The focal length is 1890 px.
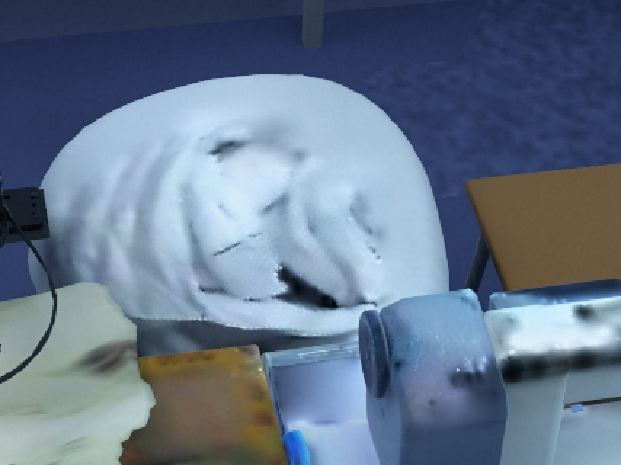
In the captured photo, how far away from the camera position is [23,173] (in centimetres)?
355.6

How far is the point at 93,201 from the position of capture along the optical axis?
8.039 ft

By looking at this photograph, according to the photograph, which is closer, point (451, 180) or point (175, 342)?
point (175, 342)

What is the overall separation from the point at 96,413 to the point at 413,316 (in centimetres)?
37.1

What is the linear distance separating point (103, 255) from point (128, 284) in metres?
0.053

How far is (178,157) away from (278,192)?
0.154m

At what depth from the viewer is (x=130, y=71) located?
378.8 cm

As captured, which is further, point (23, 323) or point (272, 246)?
point (272, 246)

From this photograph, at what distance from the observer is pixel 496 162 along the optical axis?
3.629 meters

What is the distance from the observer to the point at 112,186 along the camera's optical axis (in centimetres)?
246.0

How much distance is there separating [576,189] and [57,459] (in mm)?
1178

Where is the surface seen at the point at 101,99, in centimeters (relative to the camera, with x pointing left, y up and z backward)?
(41.3, 26.3, -372.2)

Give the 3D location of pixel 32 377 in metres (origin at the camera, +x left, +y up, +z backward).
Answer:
(0.310, -0.161, -2.109)

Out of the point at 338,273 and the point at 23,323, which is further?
the point at 338,273

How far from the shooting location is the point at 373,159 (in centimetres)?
245.2

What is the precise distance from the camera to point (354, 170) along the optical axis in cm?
243.8

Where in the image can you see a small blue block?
(301, 451)

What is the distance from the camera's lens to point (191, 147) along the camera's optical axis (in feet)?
8.144
